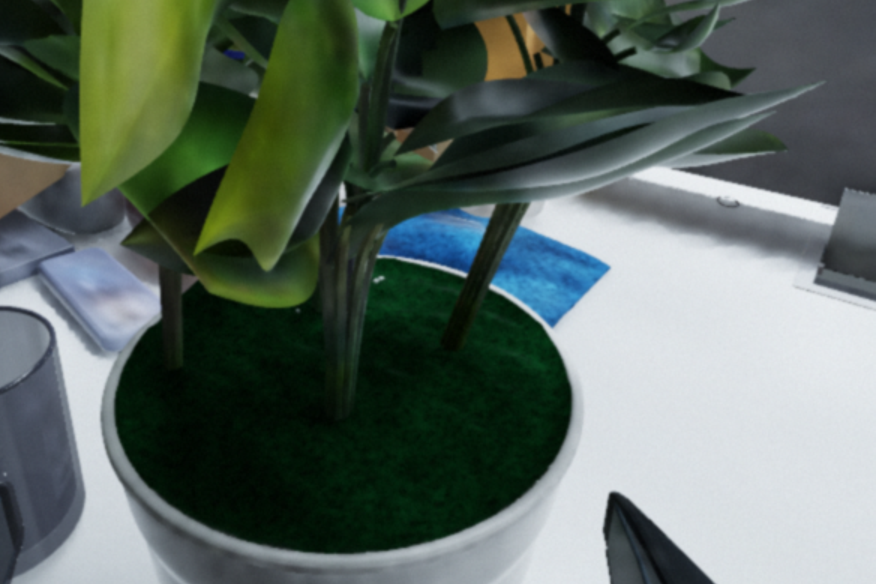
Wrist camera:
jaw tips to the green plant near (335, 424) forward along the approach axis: 9.3 cm.
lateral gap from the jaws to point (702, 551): Right by 16.0 cm.
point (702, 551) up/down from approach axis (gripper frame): Down by 19.7 cm.
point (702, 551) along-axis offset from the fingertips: 16.2 cm.
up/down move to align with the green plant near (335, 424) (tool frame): Down by 6.1 cm.
